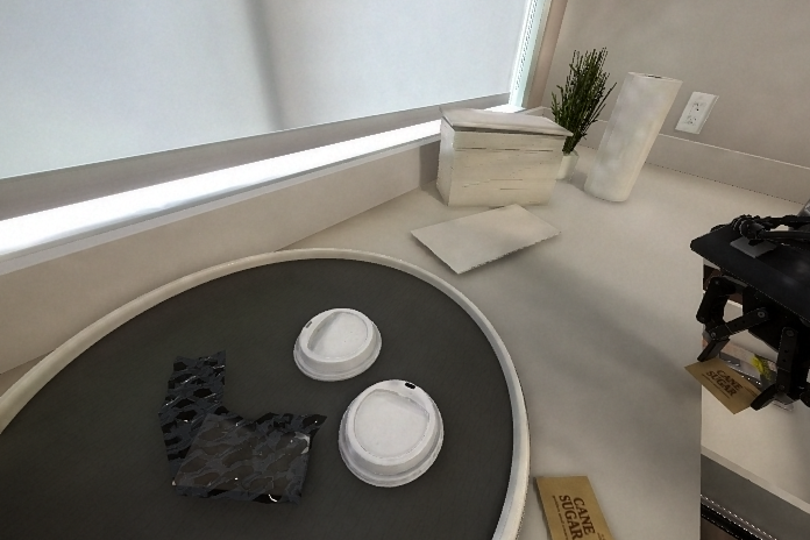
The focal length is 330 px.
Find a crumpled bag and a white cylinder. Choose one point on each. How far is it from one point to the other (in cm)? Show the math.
Crumpled bag: pixel (248, 452), depth ≈ 26.0 cm
White cylinder: pixel (634, 107), depth ≈ 72.6 cm
Difference across the image ≈ 75.3 cm
Depth difference = 72.6 - 26.0 = 46.6 cm
Distance = √(difference across the image² + depth difference²) = √(75.3² + 46.6²) = 88.6 cm
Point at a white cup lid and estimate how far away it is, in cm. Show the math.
Location: (336, 352)
Opposite edges: (307, 375), (366, 316)
Span in pixels = √((366 - 307)² + (375 - 316)²) = 83 px
True span ≈ 8.4 cm
Depth = focal length · true span / span in pixels = 330 · 8.4 / 83 = 33.4 cm
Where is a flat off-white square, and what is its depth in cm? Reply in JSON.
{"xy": [455, 250], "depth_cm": 56.1}
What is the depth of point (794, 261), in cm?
24.3
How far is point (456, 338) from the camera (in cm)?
39.2
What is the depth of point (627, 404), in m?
0.371
